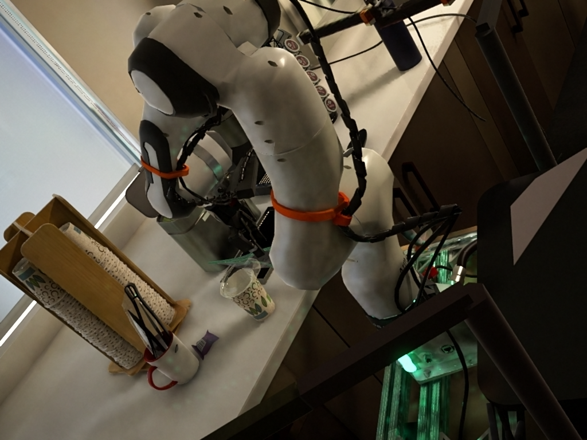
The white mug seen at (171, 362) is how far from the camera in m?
1.35
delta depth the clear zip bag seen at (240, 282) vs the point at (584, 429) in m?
0.60
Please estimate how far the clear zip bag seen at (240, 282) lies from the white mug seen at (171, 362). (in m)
0.25
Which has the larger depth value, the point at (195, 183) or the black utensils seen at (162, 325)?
black utensils seen at (162, 325)
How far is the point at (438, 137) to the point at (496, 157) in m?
0.41
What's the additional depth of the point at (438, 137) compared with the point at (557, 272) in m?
1.03
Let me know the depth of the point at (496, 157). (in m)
2.15
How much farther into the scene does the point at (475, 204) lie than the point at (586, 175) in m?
1.08
